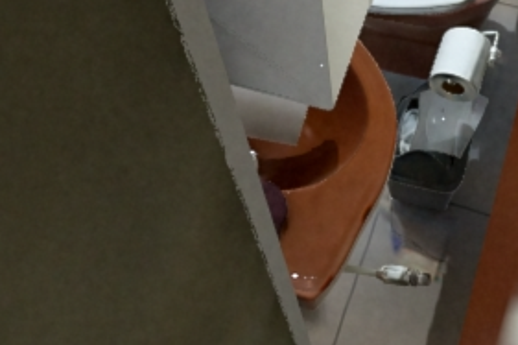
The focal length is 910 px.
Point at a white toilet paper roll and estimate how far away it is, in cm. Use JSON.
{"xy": [467, 63], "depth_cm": 161.8}
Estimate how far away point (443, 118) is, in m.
1.830
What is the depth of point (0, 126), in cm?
37.0
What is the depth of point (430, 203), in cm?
204.0
